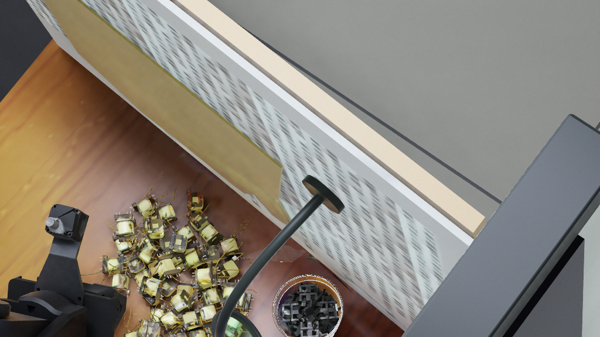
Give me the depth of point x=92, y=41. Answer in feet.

roughly 4.8 feet

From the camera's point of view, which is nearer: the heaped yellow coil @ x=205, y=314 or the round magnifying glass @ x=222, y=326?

the round magnifying glass

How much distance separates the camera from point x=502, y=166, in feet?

roughly 7.8 feet

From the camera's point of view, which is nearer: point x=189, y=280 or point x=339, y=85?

point x=189, y=280

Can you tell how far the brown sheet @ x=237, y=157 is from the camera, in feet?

roughly 4.6 feet

